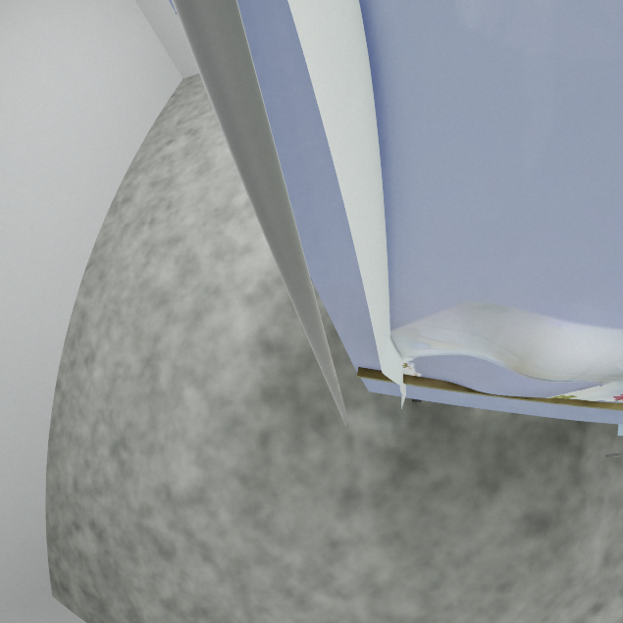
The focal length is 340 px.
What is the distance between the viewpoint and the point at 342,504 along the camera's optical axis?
1.318 metres

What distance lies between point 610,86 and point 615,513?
1.915 meters

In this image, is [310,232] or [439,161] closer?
[439,161]

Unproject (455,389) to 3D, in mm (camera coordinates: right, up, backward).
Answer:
(333, -179, -709)

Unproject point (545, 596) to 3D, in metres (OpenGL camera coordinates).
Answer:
(1.105, -1.334, -0.881)

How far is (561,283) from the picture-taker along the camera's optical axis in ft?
0.841

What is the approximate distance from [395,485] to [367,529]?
24.4 centimetres

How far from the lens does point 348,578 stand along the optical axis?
117.6cm

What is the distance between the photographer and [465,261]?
0.927 feet

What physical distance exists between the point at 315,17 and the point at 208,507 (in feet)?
5.982

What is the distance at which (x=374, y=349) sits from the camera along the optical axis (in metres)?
0.618

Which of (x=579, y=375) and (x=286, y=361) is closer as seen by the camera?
(x=579, y=375)

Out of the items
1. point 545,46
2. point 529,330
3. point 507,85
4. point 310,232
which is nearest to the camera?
point 545,46

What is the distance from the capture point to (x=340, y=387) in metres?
1.516

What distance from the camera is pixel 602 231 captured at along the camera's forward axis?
180mm

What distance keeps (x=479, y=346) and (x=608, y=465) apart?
1474 millimetres

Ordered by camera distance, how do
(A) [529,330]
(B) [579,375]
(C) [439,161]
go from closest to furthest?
(C) [439,161] < (A) [529,330] < (B) [579,375]

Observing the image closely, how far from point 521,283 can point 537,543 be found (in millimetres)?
1538

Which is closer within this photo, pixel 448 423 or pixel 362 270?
pixel 362 270

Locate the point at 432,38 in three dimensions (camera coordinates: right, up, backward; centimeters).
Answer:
(5.4, 13.0, -11.4)

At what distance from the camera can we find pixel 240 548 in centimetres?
133.3

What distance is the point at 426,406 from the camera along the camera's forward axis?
1390mm

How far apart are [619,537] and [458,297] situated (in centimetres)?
183.3
